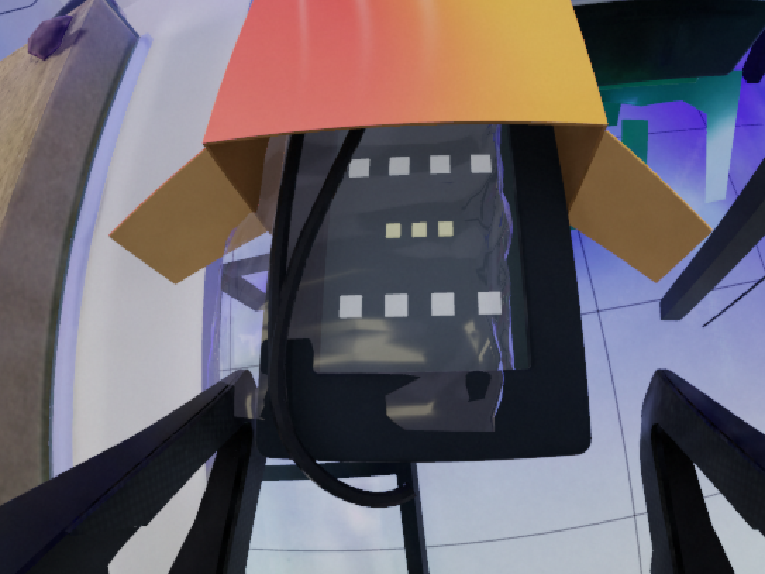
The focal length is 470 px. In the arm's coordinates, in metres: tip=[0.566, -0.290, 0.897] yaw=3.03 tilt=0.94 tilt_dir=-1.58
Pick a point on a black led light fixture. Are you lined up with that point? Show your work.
Black led light fixture: pixel (534, 192)
Where the gripper would land, going straight down: (515, 447)
Offset right in the picture ~ 0.022 m
Offset up in the picture ~ 0.045 m
Picture right, in the arm's axes = (cos(yaw), sin(yaw)) = (cos(3.03), sin(3.03)) = (-0.994, 0.111)
Picture up, in the arm's axes = (-sin(yaw), cos(yaw)) = (-0.111, -0.994)
Move = offset right * picture right + offset up * picture up = 0.022 * (-0.994, 0.111) + 0.045 * (-0.111, -0.994) = (-0.027, -0.042) m
New position = tip + move = (0.566, -0.290) + (-0.027, -0.042) = (0.539, -0.332) m
Distance to move = sqrt((-0.027)**2 + (-0.042)**2) = 0.050 m
Lined up (within 0.02 m)? 0.050 >= 0.02, so no
